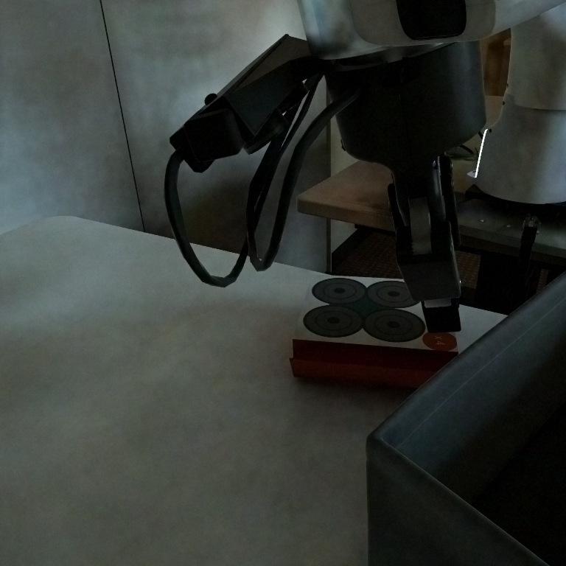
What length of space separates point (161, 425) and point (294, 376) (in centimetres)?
11.0

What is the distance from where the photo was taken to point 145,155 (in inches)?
46.43

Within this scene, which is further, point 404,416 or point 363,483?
point 363,483

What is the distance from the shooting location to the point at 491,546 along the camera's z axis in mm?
150

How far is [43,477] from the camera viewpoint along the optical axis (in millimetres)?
340

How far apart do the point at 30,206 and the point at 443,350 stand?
848 mm

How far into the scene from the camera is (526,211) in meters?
0.78

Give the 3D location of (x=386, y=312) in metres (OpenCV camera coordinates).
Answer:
(0.086, 0.025, 0.425)

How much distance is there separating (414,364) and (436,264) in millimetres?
143

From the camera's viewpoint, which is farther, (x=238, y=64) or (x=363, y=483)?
(x=238, y=64)

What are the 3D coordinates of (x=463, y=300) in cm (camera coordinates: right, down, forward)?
(65.1, 6.2, 184.4)

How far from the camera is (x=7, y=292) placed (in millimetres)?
566

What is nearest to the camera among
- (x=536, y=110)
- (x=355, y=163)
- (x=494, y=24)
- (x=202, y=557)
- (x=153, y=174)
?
(x=494, y=24)

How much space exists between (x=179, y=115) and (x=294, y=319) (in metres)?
0.92

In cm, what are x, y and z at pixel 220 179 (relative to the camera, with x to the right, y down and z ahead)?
(-17.6, -29.3, 144.7)

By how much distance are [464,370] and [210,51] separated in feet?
4.17

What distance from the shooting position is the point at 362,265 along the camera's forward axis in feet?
7.54

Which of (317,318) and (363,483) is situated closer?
(363,483)

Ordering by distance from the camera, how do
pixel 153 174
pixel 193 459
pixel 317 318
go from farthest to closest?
pixel 153 174, pixel 317 318, pixel 193 459

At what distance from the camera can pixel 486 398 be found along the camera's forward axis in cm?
26.3

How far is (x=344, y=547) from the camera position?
0.941ft

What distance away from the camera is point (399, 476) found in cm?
17.6

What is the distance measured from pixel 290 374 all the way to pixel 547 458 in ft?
0.63
